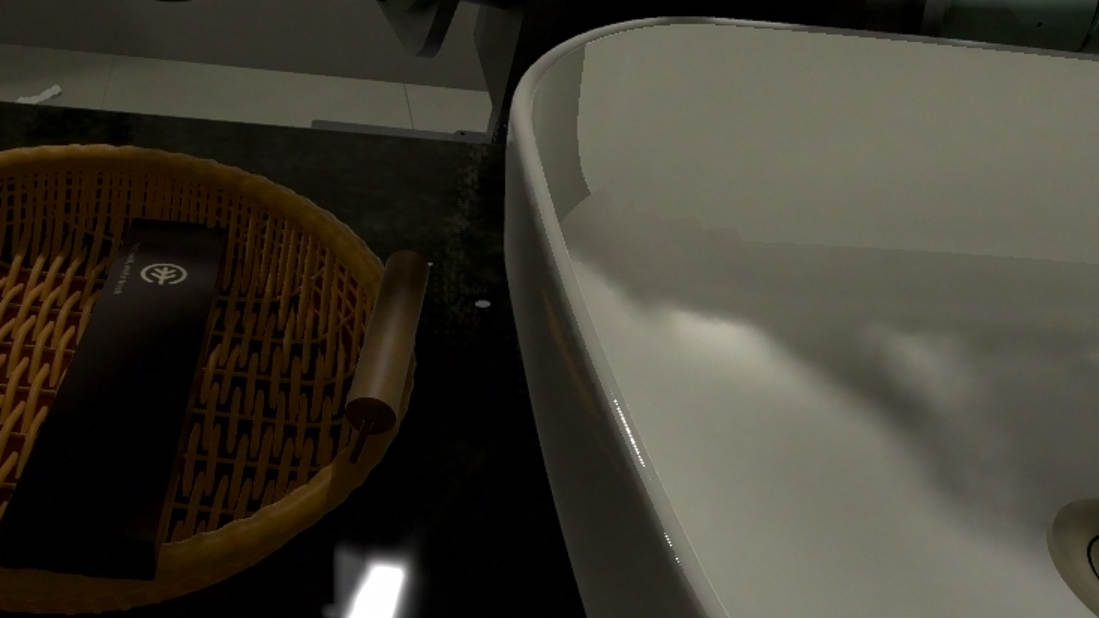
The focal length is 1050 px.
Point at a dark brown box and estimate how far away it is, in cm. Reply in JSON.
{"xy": [144, 338], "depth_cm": 34.1}
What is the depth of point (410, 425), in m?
0.384
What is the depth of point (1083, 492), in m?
0.370
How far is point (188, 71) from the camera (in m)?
2.139
